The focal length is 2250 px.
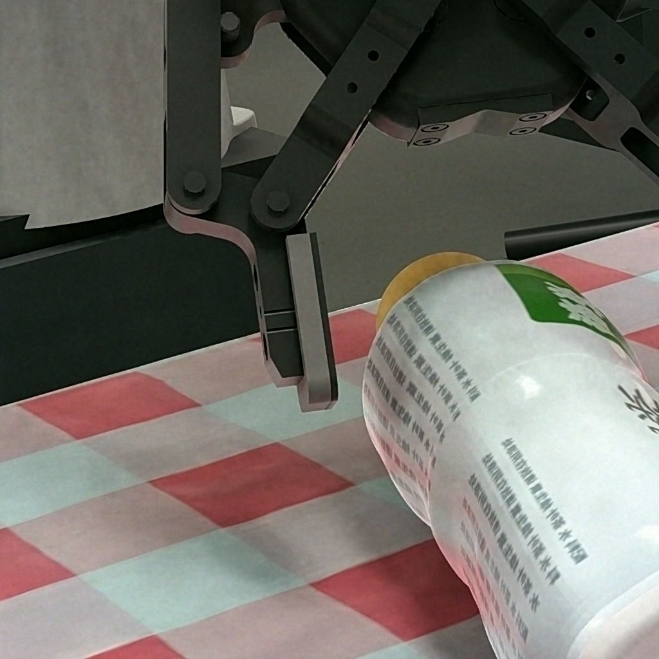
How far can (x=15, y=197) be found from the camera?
0.813 meters

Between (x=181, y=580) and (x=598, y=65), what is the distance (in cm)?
15.6

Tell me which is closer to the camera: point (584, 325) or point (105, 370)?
point (584, 325)

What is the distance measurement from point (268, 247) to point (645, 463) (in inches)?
4.56

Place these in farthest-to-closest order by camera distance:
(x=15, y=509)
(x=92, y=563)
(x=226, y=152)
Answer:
(x=226, y=152)
(x=15, y=509)
(x=92, y=563)

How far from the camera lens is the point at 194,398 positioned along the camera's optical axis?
2.146 feet

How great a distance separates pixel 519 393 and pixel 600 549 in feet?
0.256

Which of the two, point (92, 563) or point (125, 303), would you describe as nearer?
point (92, 563)

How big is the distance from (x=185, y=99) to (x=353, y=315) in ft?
0.719

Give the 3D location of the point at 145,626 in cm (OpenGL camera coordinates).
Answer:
(-4.2, -6.8, -51.4)

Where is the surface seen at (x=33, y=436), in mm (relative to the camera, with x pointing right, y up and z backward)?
(-84, -30, -634)

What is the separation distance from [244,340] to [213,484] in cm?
11.3

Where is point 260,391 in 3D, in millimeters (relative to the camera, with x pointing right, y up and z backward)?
(-20, -18, -654)

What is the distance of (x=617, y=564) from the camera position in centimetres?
39.5

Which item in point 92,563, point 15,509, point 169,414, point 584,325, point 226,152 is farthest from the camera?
point 226,152

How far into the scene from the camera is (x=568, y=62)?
20.26 inches

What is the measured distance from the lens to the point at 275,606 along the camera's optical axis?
51.9 centimetres

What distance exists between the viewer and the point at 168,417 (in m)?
0.641

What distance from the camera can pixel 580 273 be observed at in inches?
28.86

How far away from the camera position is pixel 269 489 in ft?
1.916

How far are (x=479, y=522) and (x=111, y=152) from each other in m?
0.400

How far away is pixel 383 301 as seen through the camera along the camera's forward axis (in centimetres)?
59.2

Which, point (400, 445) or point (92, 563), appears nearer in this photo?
point (400, 445)
